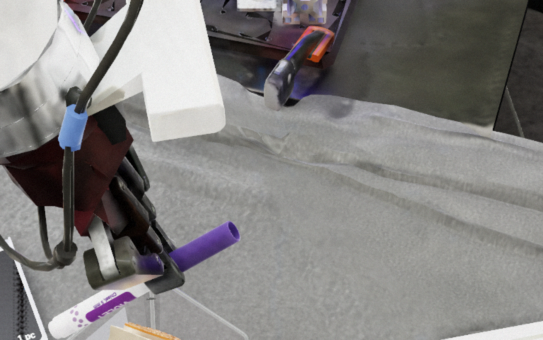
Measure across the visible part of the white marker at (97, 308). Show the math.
True size ≈ 1.4 cm
Edges: (91, 296), (102, 316)
Size in the image = √((102 - 91)² + (316 - 296)²) = 23 px
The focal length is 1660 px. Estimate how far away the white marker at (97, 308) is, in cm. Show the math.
Distance = focal length × true size / size in the image = 1660 × 1.4 / 23 = 101.0 cm
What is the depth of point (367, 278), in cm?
133.3
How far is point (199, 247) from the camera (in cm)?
100.0
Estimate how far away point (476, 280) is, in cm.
133.3
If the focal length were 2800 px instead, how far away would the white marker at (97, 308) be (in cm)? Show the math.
Distance = focal length × true size / size in the image = 2800 × 1.4 / 23 = 170.4 cm
